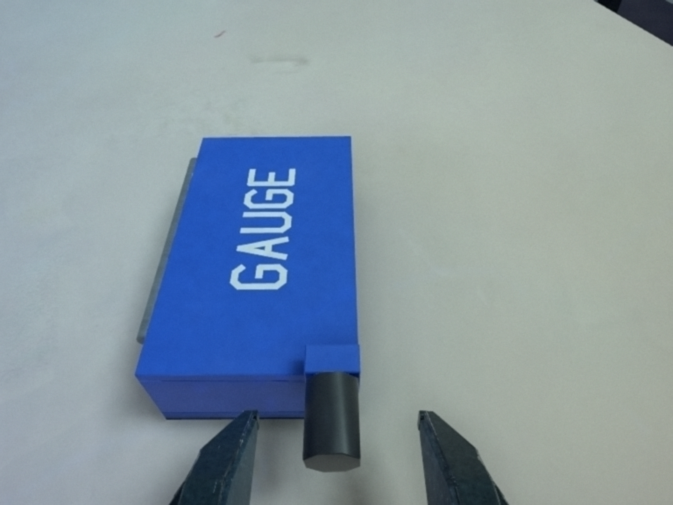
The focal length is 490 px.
**Question:** am i right that the case at (286, 345) is further from camera than the surface at (533, 85)
**Answer:** no

**Question:** am i right that the surface at (239, 481) is further from camera than the surface at (591, 458)
**Answer:** no

**Question:** am i right that the surface at (96, 450) is further from camera than the surface at (643, 176)
**Answer:** no

**Question:** How much distance separates the camera from the surface at (148, 314) in cm?
**Answer:** 14.3

